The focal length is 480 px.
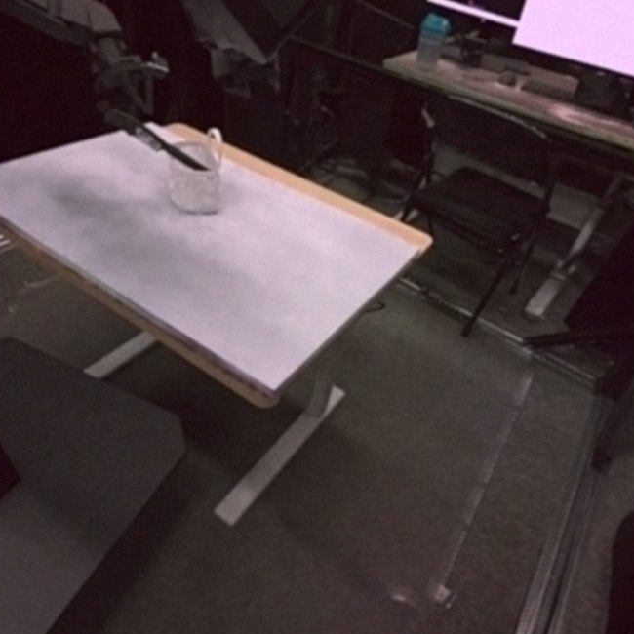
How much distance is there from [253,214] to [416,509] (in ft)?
2.78

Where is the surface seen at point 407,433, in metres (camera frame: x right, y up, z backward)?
(0.267, -0.345, -1.409)

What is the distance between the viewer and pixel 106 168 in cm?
105.1

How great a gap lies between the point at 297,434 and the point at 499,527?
1.904 ft

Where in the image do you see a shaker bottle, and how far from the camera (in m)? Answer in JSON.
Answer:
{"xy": [425, 62], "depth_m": 1.666}

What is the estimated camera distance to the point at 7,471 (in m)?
0.86

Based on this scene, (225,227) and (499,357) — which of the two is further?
(499,357)

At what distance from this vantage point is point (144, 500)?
91.1 cm

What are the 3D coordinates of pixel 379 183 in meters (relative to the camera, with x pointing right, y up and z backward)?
(0.346, 0.730, -2.618)

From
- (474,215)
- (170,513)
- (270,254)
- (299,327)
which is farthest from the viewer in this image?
(474,215)

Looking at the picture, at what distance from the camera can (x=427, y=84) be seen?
5.020 ft

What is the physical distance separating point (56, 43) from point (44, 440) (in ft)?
4.78

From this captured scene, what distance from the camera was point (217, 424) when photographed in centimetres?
134.4

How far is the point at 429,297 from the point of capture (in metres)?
1.81

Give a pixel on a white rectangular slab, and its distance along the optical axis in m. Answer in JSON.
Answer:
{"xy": [263, 322], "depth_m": 0.754}

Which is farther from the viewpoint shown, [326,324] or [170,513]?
[170,513]

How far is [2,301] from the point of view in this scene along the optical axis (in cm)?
158.4

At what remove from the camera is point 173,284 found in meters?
0.79

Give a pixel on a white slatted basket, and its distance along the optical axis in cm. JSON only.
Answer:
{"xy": [208, 202], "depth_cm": 99.7}

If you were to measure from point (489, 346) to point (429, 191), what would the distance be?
0.60 meters

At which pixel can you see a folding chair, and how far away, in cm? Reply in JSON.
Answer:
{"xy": [463, 212], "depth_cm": 160.7}
